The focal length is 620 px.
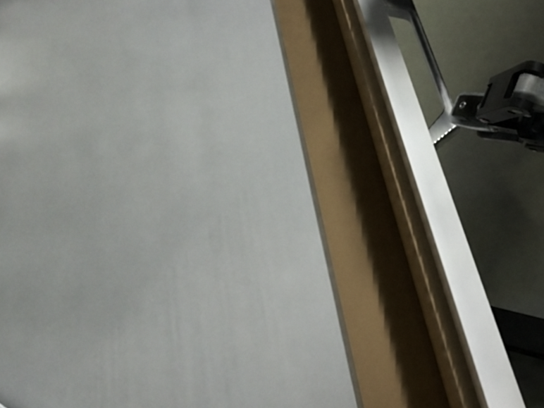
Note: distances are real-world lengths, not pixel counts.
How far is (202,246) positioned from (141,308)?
0.167 feet

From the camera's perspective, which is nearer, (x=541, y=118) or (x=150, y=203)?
(x=541, y=118)

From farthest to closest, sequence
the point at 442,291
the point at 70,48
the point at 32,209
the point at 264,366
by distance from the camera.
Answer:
the point at 70,48
the point at 32,209
the point at 442,291
the point at 264,366

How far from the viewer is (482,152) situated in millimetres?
1425

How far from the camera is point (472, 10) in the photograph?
1656 mm

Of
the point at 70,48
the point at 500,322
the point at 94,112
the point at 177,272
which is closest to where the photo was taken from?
the point at 177,272

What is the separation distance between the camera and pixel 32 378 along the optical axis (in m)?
0.351

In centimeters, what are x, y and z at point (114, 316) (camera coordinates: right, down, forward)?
(-9.3, 6.6, 35.8)

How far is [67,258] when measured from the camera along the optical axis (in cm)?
39.0

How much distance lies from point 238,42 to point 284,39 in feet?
0.988

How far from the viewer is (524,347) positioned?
43.41 inches

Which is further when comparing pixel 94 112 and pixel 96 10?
pixel 96 10

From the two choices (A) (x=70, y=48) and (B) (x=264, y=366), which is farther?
(A) (x=70, y=48)

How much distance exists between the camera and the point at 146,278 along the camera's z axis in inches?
14.41

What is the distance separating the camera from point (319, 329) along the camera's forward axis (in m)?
0.321

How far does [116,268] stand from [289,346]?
124mm

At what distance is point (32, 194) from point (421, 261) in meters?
0.268

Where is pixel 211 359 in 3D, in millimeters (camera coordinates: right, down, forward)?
(-33, 84, 328)

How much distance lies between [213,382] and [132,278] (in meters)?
0.087

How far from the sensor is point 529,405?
1117mm

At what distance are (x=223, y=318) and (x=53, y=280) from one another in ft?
0.393

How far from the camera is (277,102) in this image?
41.1cm

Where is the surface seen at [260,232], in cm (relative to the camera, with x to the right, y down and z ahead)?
(-0.7, 1.7, 36.2)
